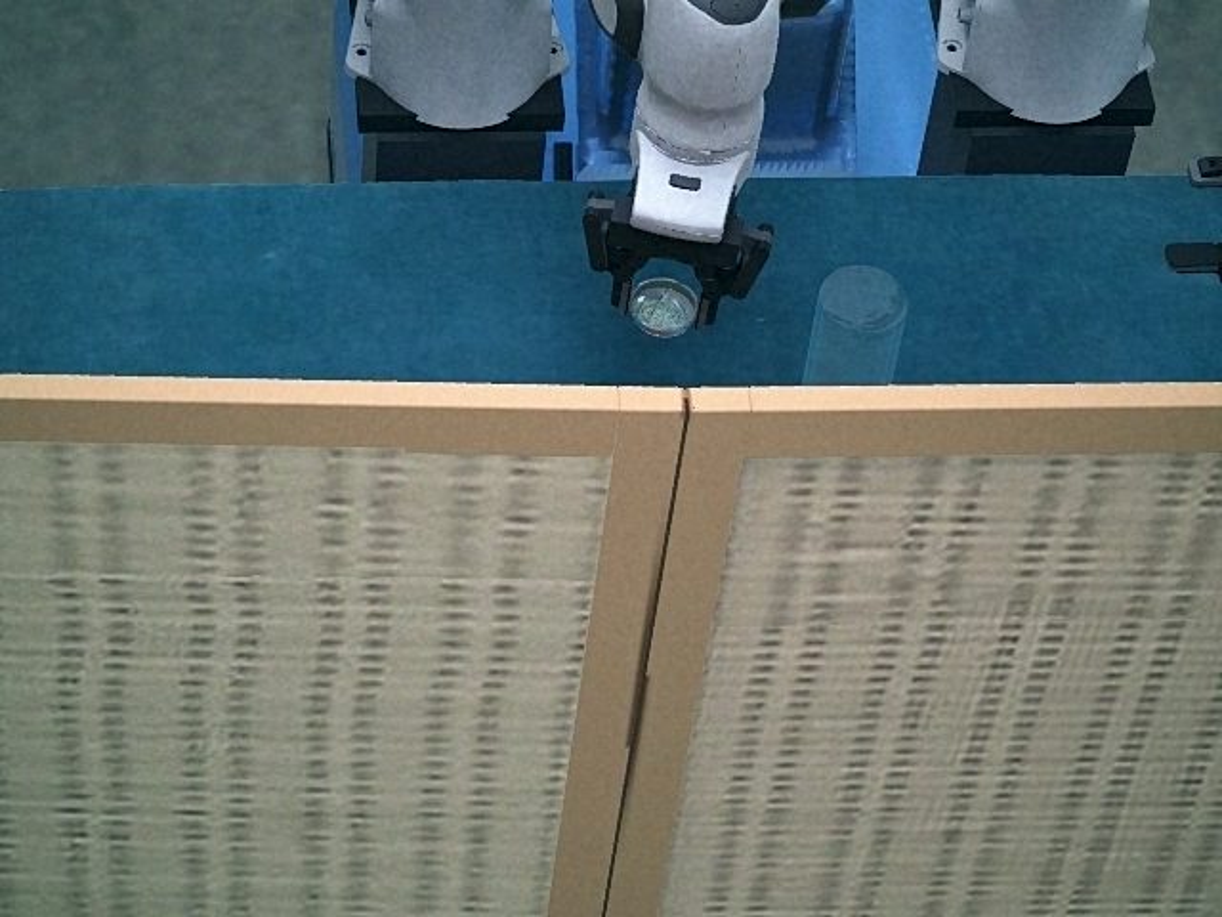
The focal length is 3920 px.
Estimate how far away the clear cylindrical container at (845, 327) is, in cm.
294.0
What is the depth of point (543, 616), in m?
1.942
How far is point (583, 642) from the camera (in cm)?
196.1
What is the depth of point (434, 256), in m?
3.150
